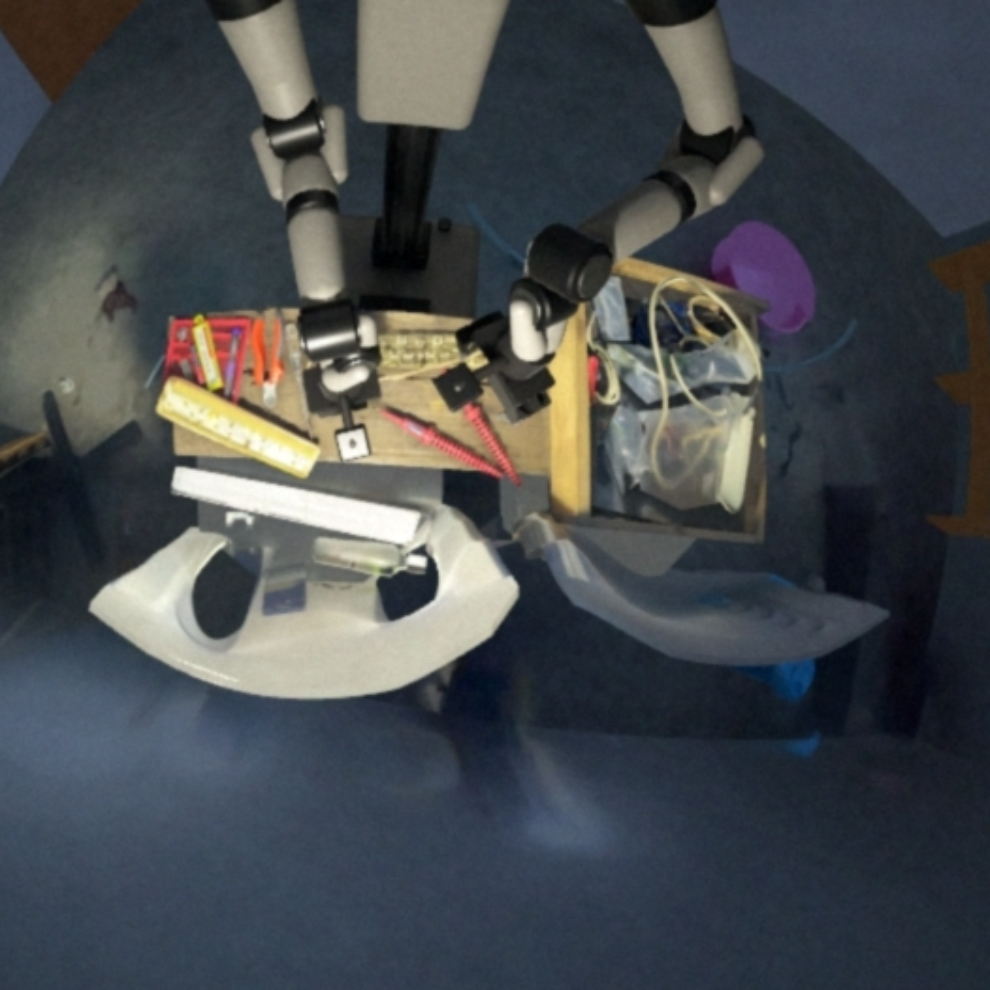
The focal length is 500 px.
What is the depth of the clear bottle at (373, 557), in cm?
83.0
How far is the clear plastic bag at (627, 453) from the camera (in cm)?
77.2
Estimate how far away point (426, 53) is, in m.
0.413
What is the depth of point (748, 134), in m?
0.395
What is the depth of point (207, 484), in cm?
74.5
